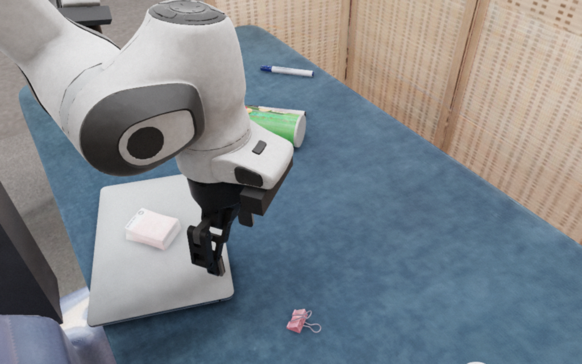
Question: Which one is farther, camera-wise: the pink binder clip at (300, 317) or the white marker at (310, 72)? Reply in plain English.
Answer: That would be the white marker.

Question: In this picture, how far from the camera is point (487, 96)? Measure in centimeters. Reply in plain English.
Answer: The camera is 122.8 cm from point (487, 96).

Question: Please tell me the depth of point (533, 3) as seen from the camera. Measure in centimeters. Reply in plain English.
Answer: Approximately 102.8 cm.

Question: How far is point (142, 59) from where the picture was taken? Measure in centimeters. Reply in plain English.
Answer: About 38.8 cm from the camera.

